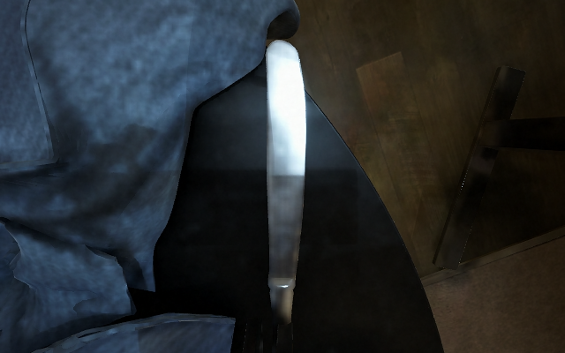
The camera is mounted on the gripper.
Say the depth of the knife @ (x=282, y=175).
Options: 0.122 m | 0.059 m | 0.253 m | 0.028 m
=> 0.122 m
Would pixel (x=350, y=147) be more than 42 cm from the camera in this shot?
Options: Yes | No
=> Yes
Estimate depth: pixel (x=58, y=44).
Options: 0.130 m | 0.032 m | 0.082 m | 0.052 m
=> 0.130 m
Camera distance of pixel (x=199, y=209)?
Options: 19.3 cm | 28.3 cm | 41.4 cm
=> 19.3 cm
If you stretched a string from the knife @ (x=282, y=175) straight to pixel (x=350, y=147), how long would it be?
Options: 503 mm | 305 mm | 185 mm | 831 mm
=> 831 mm
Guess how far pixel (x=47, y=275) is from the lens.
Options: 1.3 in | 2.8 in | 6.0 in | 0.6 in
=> 6.0 in
